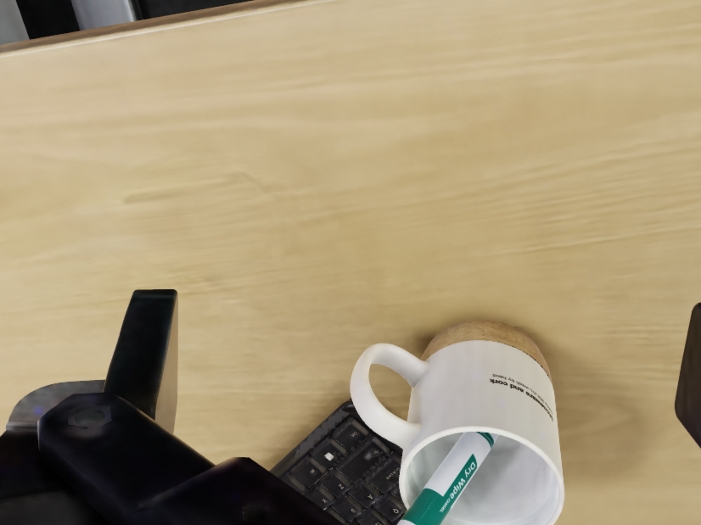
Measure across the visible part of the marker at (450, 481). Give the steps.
Actual size: about 1.8 cm
Edge pixels: (436, 471), (463, 490)
Size in pixels = sqrt((463 - 436)^2 + (490 - 471)^2) = 33 px
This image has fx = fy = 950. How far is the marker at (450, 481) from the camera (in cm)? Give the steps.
Depth = focal length * actual size / size in pixels = 950 * 1.8 / 33 = 51.8 cm
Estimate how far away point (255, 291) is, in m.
0.626
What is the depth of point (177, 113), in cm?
58.0
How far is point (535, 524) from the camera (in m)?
0.529
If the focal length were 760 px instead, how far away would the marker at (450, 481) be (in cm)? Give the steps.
Depth = focal length * actual size / size in pixels = 760 * 1.8 / 33 = 41.5 cm
